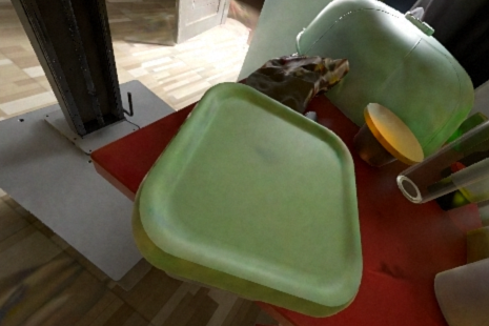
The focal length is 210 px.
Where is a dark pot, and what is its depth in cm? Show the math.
Pixel: (372, 149)
Endpoints: (357, 133), (384, 165)
Size in the image = sqrt((384 - 357)^2 + (165 - 133)^2) = 42 px
Real size ≈ 7.7 cm
Distance = focal length * real size / size in the image = 210 * 7.7 / 42 = 38.5 cm
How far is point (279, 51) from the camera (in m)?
1.344
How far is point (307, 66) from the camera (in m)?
0.391
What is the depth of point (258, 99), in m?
0.171
